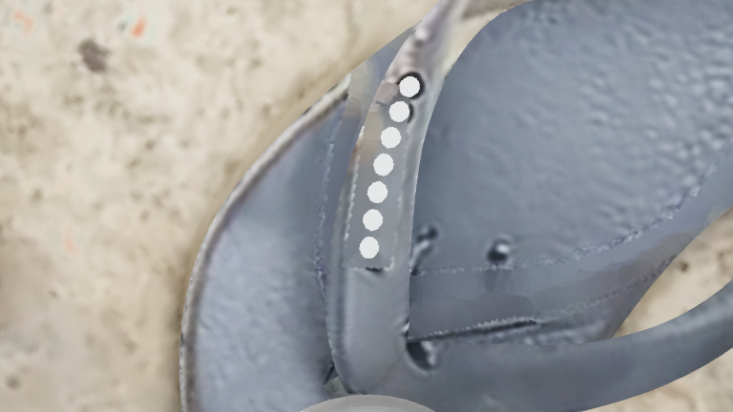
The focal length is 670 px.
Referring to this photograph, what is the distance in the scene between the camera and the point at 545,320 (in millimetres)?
183

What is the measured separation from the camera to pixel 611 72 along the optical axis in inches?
7.19

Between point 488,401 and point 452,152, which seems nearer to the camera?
point 488,401

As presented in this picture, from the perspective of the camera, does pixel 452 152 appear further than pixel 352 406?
Yes

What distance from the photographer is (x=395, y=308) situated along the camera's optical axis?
0.491ft

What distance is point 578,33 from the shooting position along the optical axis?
0.603ft

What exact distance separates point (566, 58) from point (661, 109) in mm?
29

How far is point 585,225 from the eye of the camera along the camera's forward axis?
0.600ft

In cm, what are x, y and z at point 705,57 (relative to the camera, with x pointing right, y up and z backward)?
(9.1, 4.0, -18.0)

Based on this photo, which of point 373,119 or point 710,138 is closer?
point 373,119

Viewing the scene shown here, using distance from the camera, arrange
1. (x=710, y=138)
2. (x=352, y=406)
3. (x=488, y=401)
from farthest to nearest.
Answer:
(x=710, y=138), (x=488, y=401), (x=352, y=406)

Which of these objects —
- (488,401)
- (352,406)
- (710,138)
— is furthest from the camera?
(710,138)

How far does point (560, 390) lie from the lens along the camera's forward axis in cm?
14.4

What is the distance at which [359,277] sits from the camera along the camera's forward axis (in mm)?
148

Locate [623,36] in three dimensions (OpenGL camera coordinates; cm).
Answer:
(7.0, 4.6, -18.2)

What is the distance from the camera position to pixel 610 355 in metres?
0.143

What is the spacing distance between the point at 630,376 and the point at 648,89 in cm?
8.1

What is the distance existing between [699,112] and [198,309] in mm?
149

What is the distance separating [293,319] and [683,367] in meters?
0.101

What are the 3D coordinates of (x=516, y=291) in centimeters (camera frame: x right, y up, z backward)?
(4.1, -2.4, -18.4)

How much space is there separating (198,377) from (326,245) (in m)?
0.054

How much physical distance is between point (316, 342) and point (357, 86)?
74 mm

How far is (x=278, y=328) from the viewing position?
0.627 ft
